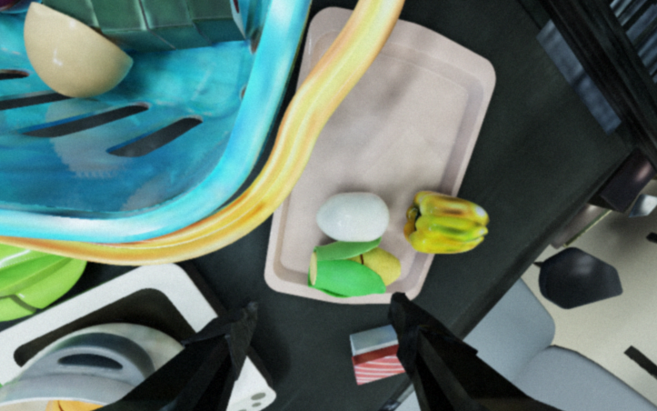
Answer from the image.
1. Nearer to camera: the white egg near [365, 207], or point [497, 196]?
the white egg near [365, 207]
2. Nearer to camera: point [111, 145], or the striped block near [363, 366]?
point [111, 145]
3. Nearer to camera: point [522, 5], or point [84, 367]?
point [84, 367]
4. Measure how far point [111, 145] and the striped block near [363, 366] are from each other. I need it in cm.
roughly 24.9 cm
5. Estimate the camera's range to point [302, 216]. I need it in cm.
roughly 21.2 cm
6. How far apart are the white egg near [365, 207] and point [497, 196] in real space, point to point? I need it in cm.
roughly 14.9 cm
